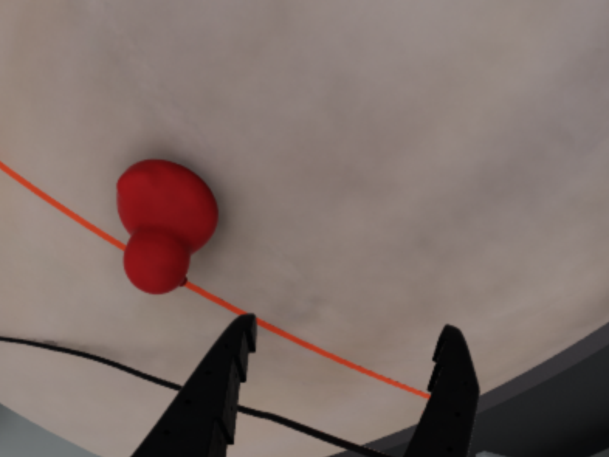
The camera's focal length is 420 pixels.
- Advance the TCP 8cm along its approach direction: would it remain short of the red duck at (165,208)?
- no
- am i left of the surface at (547,251)
- yes
- How far should the hand move laterally to line up with the red duck at (165,208), in cm?
- 5.3cm to the left to line up with the red duck at (165,208).
- distance from fingertips to the surface at (323,112), in cm?
- approx 7.1cm
- From the tips of the fingers, how far is it to the surface at (309,147), in cm?
- 6.4cm in a straight line.
